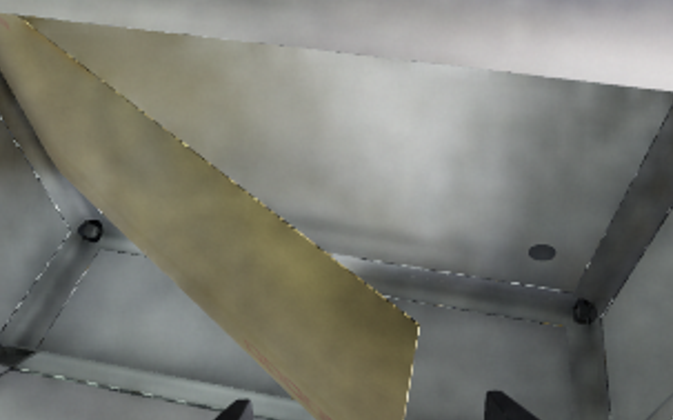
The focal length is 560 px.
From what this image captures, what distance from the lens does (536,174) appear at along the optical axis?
21.8cm

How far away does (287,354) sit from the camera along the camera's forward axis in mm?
169

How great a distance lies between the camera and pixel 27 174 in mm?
269

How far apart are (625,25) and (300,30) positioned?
0.048 m

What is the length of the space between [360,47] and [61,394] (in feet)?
0.661

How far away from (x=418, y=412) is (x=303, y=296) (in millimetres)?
143

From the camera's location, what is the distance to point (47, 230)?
288 millimetres

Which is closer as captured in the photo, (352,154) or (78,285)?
(352,154)

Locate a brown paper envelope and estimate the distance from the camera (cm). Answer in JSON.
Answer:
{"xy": [305, 325], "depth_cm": 14.0}

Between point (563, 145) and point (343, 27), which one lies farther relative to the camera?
point (563, 145)

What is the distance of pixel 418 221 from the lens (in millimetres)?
255

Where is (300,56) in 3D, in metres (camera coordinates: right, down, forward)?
(-0.012, -0.055, 0.203)

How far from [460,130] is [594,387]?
5.35 inches

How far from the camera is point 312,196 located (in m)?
0.260

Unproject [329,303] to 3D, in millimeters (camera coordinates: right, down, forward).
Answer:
(-1, 20, 122)

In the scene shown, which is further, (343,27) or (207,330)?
(207,330)

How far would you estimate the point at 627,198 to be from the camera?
0.216 metres

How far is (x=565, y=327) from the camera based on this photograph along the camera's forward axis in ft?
0.886
